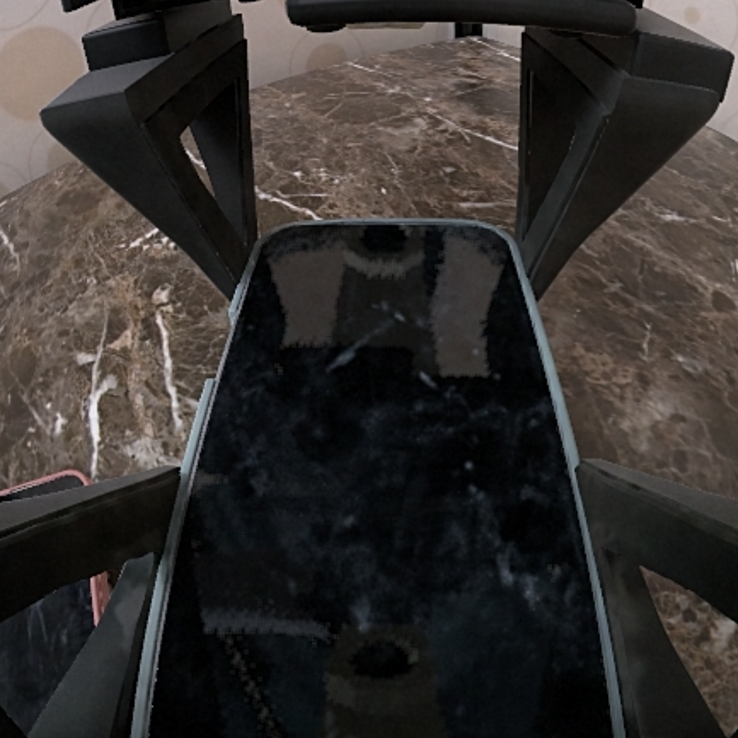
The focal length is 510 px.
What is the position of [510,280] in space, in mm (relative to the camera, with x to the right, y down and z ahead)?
(36, -22, 123)

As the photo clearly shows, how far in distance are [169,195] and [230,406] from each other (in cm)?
4.4

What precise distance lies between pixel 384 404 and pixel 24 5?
56.3 centimetres

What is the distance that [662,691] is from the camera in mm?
56

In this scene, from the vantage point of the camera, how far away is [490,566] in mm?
76

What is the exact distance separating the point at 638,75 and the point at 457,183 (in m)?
0.26

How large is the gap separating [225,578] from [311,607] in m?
0.01

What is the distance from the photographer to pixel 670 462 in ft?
0.56

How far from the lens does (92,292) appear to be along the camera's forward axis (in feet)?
0.91

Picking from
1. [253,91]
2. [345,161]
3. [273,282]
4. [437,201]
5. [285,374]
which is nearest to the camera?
[285,374]

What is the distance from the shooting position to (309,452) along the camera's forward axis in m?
0.09

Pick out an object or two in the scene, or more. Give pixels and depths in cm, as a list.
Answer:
- light blue phone case [140,716]: 5.9 cm
- black phone [369,609]: 7.2 cm

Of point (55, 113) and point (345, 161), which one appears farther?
point (345, 161)

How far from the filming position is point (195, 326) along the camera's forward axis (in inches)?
9.74

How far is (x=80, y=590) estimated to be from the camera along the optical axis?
0.15 m

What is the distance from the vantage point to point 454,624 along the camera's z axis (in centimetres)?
7.0

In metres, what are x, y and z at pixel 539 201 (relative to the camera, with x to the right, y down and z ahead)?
(0.045, -0.044, 0.123)

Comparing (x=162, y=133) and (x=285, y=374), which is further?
(x=285, y=374)
